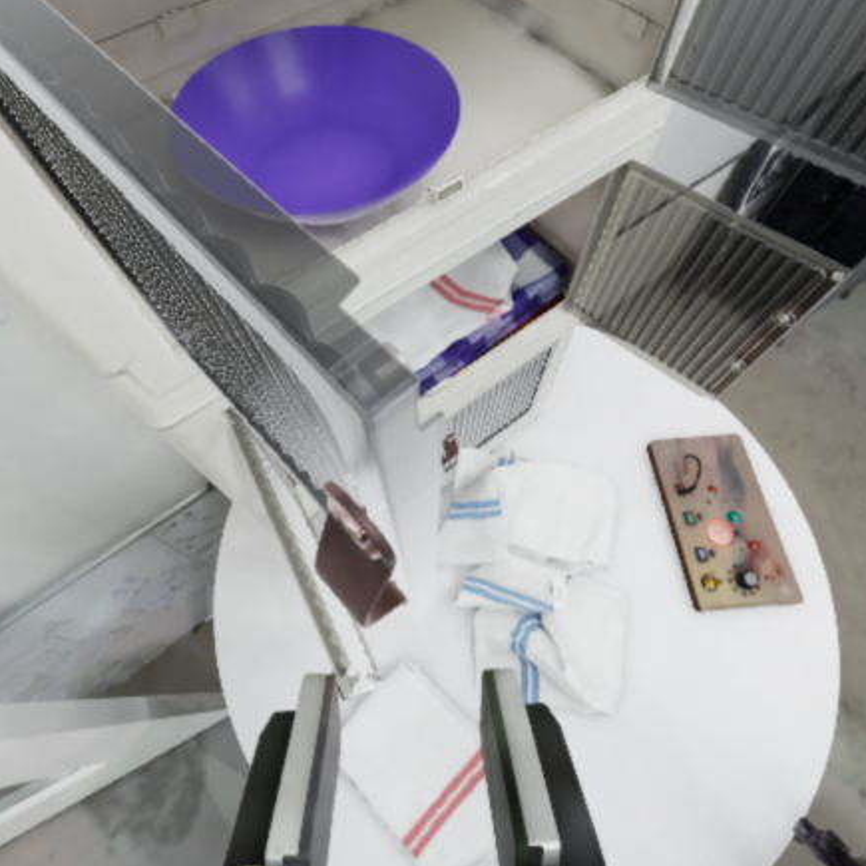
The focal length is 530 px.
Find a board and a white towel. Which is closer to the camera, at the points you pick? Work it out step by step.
Board: at (731, 520), depth ≈ 79.8 cm
White towel: at (562, 669), depth ≈ 63.6 cm
Depths: 63.6 < 79.8
Answer: white towel
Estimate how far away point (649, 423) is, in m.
0.90
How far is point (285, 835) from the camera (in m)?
0.08
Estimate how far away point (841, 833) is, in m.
1.23
